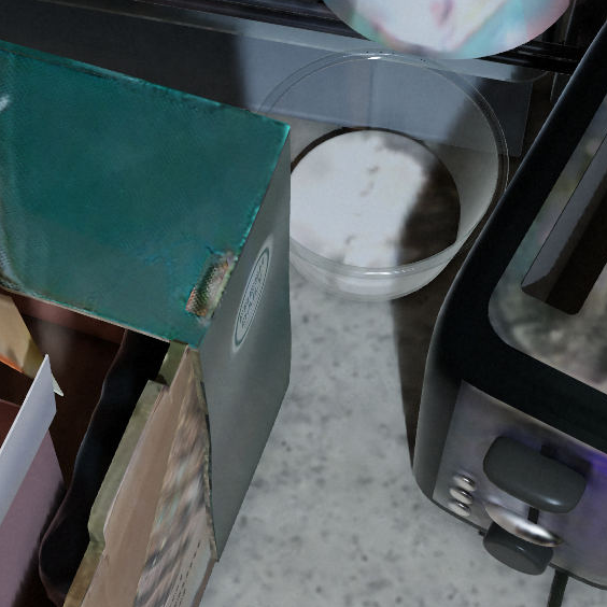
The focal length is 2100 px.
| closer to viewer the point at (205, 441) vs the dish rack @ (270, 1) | the point at (205, 441) |
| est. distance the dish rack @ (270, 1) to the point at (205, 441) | 28.5 cm |
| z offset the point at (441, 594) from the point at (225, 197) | 23.6 cm |
